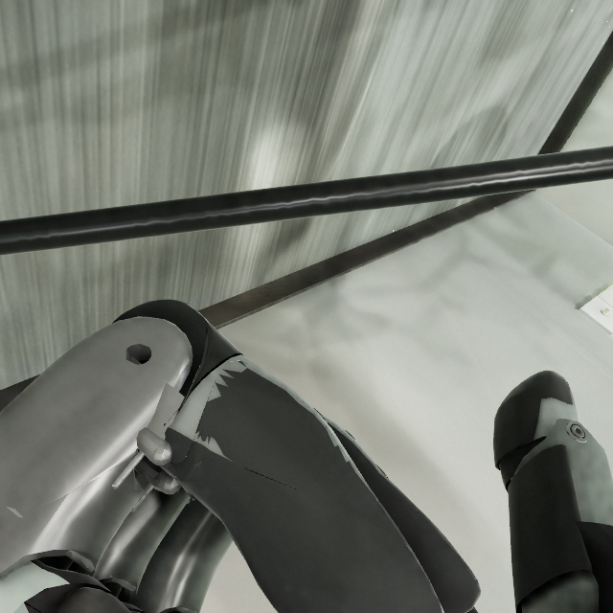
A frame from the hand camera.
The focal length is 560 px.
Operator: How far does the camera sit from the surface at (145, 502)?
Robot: 0.063 m
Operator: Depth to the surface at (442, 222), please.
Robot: 1.353 m
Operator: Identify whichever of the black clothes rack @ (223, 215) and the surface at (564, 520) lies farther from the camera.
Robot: The black clothes rack @ (223, 215)
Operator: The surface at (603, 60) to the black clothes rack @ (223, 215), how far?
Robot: 1.379 m
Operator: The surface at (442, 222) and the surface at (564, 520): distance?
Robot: 1.316 m
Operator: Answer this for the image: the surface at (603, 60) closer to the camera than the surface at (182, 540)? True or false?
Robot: False
